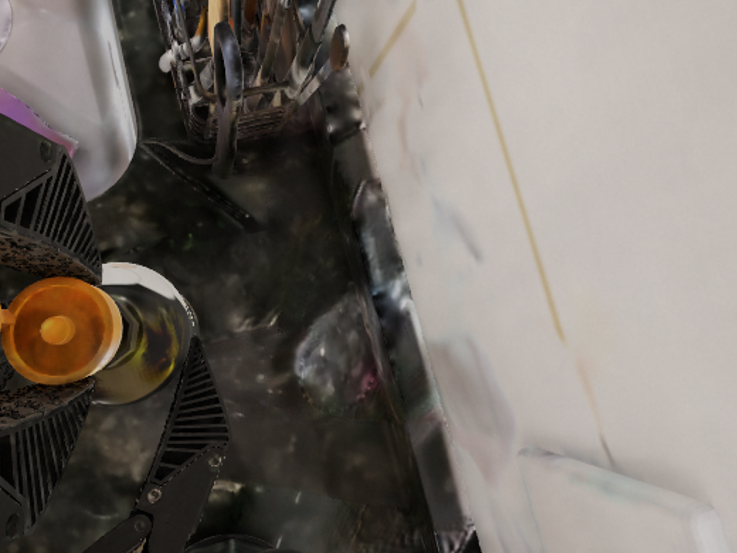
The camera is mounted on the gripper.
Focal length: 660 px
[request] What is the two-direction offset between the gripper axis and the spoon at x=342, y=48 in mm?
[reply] Right by 74 mm and up by 127 mm
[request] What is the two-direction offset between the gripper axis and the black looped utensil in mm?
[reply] Right by 27 mm and up by 119 mm
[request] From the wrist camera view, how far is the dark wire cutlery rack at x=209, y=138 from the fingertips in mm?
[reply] 268 mm
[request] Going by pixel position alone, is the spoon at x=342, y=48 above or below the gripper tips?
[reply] Above
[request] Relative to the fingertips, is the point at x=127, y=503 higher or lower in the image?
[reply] Lower
